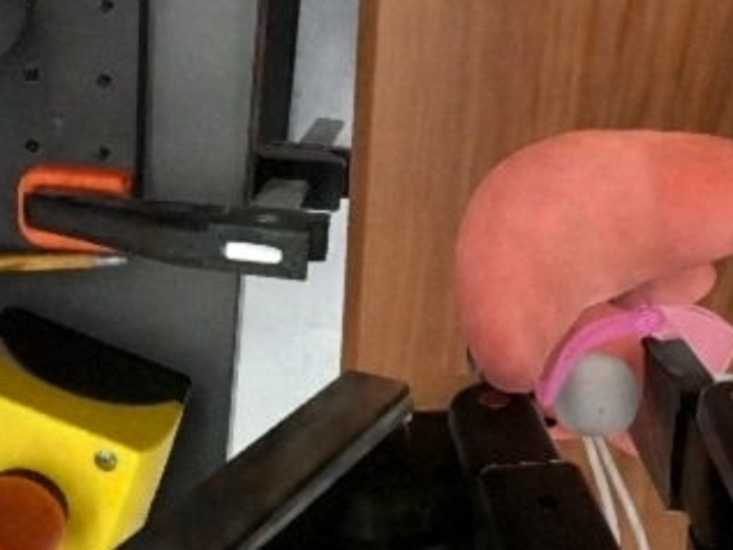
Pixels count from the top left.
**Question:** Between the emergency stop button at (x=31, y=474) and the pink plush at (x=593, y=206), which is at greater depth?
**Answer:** The emergency stop button is further.

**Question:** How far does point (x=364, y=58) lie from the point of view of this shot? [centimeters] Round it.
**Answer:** It's 26 cm away.

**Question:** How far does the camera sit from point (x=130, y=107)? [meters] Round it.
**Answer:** 0.30 m from the camera.

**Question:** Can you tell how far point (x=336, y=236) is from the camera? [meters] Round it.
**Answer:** The depth is 1.07 m.

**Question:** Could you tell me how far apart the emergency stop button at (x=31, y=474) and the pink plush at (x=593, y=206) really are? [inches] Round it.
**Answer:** Straight line: 9 in.

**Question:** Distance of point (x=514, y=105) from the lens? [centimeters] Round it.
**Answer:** I'd say 26 cm.

